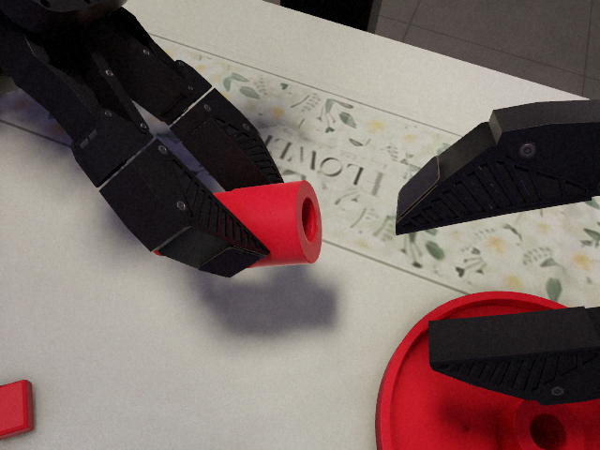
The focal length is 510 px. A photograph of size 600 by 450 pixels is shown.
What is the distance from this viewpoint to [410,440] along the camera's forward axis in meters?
0.321

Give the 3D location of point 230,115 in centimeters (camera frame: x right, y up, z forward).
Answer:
(-3.8, 6.0, 27.7)

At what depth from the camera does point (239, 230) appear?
0.779ft

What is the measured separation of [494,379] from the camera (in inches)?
8.17

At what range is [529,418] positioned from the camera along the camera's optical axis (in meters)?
0.305

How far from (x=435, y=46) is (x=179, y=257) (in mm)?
1665

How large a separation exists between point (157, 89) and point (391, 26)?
1.642 m

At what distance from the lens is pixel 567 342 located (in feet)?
0.646

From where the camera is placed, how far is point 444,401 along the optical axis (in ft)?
1.099

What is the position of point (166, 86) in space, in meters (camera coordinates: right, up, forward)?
(-0.067, 0.070, 0.255)

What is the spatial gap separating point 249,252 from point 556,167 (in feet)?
0.432

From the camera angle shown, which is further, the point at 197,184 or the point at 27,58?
the point at 197,184

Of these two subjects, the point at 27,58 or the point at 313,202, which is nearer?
the point at 27,58

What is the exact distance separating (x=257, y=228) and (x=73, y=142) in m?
0.089

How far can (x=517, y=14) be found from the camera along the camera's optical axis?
1820mm

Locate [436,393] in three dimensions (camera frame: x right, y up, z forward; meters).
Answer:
(0.091, -0.112, 0.338)

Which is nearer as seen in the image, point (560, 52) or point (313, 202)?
point (313, 202)

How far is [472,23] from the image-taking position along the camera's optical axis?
1772mm

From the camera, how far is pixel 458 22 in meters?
1.769

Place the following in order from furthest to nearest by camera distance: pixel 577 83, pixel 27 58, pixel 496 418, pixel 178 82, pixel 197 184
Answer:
pixel 577 83 → pixel 496 418 → pixel 178 82 → pixel 197 184 → pixel 27 58

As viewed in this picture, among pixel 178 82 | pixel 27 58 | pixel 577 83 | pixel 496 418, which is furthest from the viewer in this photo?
pixel 577 83

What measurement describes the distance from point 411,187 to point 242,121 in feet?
0.415

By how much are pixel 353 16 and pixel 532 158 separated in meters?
0.704
